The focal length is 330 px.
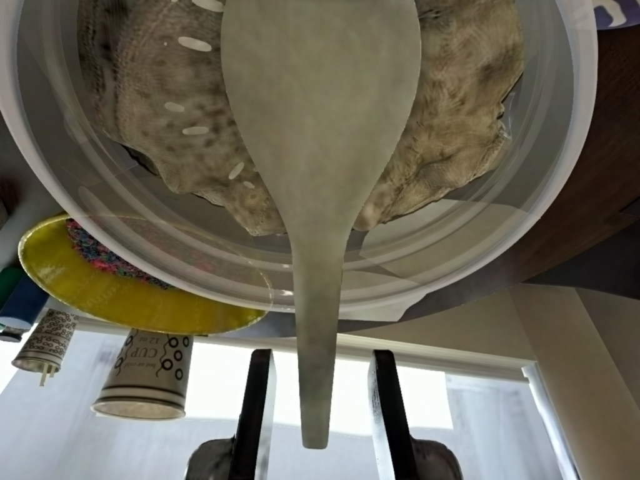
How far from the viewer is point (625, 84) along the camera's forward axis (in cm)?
19.6

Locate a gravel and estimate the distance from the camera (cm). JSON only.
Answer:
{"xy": [110, 265], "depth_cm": 29.1}

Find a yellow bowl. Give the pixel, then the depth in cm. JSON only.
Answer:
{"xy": [139, 312], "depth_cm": 31.5}

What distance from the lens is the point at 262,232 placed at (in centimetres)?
10.8

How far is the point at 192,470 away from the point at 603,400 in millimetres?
1541

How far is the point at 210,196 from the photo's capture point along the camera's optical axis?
4.15 inches

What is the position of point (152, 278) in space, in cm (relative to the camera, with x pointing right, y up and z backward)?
(-15.5, -3.6, -30.9)

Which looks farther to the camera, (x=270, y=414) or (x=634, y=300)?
(x=634, y=300)

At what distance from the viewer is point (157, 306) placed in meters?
0.323

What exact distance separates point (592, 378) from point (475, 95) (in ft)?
5.083

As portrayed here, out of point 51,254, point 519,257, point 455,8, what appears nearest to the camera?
point 455,8

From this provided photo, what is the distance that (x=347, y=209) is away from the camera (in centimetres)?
7.6

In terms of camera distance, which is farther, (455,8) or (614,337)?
(614,337)

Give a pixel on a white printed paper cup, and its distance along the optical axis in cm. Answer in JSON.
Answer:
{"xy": [142, 364], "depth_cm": 33.0}

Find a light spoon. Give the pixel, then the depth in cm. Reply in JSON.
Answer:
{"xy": [325, 99], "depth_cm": 7.1}

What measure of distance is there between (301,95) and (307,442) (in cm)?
11.7

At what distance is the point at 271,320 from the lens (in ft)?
1.489

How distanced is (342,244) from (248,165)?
0.036 m

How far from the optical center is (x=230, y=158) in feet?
0.296

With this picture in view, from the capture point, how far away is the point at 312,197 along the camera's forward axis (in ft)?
0.251

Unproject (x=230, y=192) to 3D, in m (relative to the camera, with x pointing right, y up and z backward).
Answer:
(-0.026, 0.014, -0.098)
